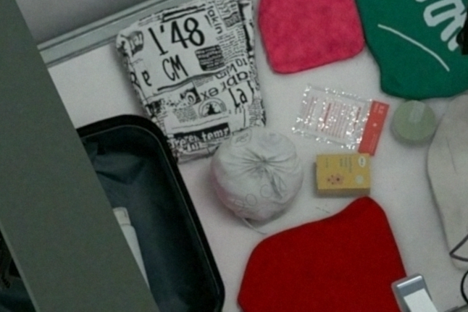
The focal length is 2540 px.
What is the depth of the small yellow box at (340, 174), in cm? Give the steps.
Physical span ≈ 9.3 cm
Edge pixels: (316, 175), (370, 173)
Span in pixels = sqrt((370 - 316)^2 + (175 - 173)^2) = 54 px
Distance from the camera = focal length * physical span / span in pixels = 2540 * 9.3 / 54 = 437.4 cm
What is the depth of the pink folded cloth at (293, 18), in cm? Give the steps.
Physical span ≈ 17.7 cm
Edge pixels: (259, 28), (354, 2)
Span in pixels = sqrt((354 - 259)^2 + (28 - 2)^2) = 98 px
Distance from the camera = focal length * physical span / span in pixels = 2540 * 17.7 / 98 = 458.8 cm
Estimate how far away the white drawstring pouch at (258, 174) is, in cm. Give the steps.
Physical span ≈ 15.9 cm
Edge pixels: (220, 144), (293, 201)
Span in pixels = sqrt((293 - 220)^2 + (201 - 144)^2) = 93 px
Distance from the camera = focal length * physical span / span in pixels = 2540 * 15.9 / 93 = 434.3 cm
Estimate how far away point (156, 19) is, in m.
4.549
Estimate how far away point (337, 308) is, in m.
4.335
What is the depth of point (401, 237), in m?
4.395
